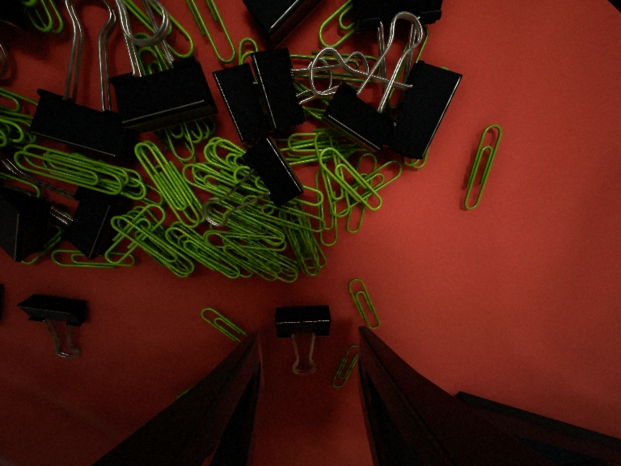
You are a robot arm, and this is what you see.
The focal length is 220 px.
Comparing how far the spot at pixel (504, 252) and the spot at pixel (17, 446) are from the camera, the nearer is the spot at pixel (504, 252).
The picture puts the black binder clip @ (285, 318) at a depth of 98 mm.
Taking depth into account, the spot at pixel (504, 252) and the green paper clip @ (213, 267) are 128 mm apart.
The depth of the green paper clip @ (213, 267) is 88 mm.
The black binder clip @ (285, 318) and the spot at pixel (175, 49) sit about 103 mm from each other.
